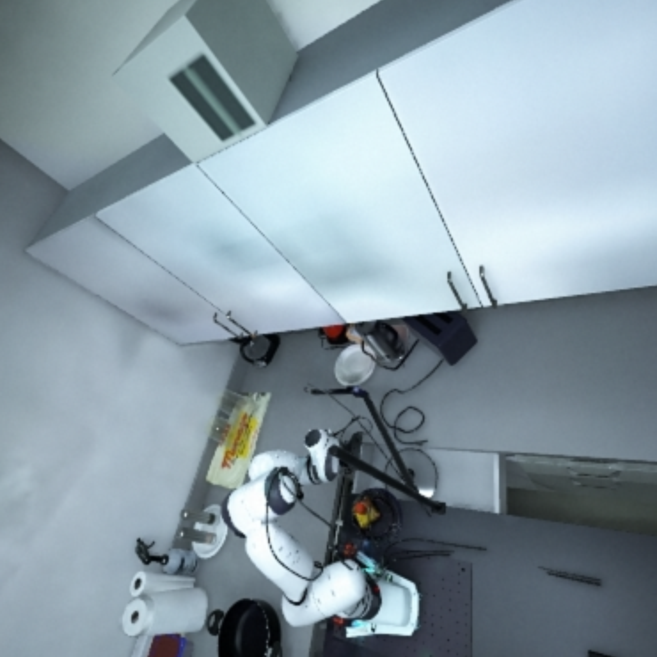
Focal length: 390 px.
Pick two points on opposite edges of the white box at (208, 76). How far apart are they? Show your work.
Physical span ≈ 36.6 cm
Endpoints: (158, 127), (273, 12)
Span in pixels = √((273 − 158)² + (127 − 12)²) = 163 px
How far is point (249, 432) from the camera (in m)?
2.106
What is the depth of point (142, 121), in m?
1.279
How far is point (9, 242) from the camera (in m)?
1.464
